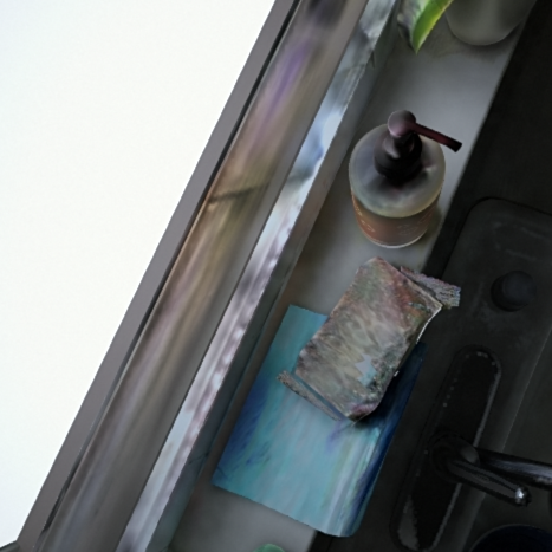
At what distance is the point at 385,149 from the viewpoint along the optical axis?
31.4 centimetres

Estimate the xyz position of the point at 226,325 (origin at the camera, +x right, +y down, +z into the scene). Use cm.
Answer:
(-3.7, 3.7, 41.7)

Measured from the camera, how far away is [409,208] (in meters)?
0.343

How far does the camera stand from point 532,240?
67.2 centimetres

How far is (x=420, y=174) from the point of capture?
0.334 meters

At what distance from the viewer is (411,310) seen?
1.392 ft

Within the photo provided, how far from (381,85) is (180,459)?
352mm

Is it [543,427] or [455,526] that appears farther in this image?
[543,427]

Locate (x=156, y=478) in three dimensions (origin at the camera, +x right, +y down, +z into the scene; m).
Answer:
(-0.087, 0.147, 0.408)

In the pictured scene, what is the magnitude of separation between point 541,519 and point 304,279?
0.605 meters

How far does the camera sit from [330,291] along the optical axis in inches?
18.21

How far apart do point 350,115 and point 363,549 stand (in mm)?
504

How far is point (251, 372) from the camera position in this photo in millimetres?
465

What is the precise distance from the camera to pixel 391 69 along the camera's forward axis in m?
0.484

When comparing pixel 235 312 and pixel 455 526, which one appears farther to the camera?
pixel 455 526

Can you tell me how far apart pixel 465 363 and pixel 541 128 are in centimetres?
32.6

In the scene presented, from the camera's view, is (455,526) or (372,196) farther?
(455,526)
